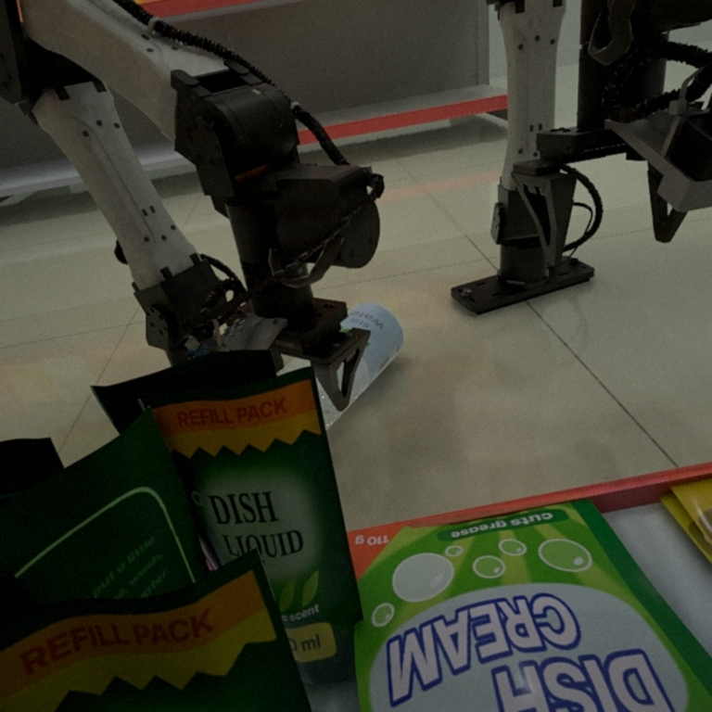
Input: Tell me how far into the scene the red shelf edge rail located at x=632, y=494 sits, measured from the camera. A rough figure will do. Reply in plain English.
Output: That's 28 cm.
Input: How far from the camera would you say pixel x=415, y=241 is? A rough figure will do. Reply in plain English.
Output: Around 97 cm.
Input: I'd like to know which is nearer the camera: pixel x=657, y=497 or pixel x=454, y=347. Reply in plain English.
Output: It's pixel x=657, y=497.
